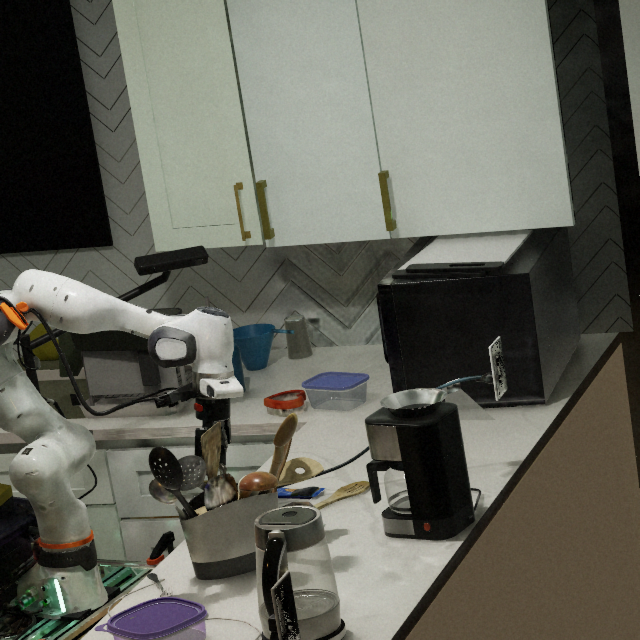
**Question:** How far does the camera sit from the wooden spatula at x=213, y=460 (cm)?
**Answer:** about 450cm

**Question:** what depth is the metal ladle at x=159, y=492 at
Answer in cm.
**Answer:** about 447cm

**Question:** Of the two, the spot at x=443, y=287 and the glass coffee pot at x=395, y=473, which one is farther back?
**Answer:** the spot at x=443, y=287

